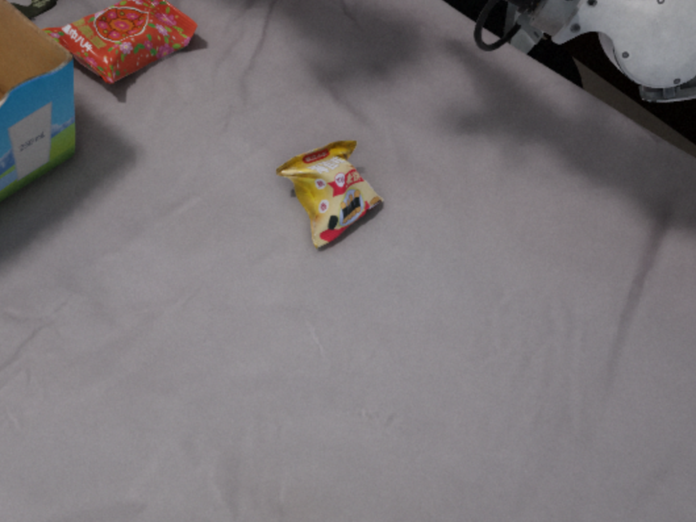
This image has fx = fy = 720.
Question: What's the depth to the red floral wipes pack at 146,20, in millimetres? Leave out the unit.
Answer: 680

Question: What's the depth to the yellow snack bag at 323,176, in millimetres? Leave out the unit.
Answer: 629

Question: What's the depth to the surface at 96,50, in millimetres? Leave out the unit.
Answer: 644

